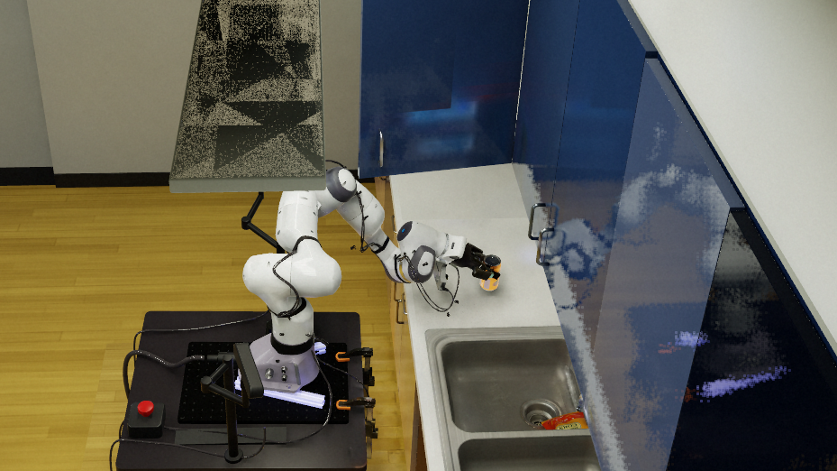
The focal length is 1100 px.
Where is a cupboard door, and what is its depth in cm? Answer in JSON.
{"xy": [423, 97], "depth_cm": 288.3}
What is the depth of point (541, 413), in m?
3.260
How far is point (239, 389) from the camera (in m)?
3.020
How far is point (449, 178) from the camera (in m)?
4.001
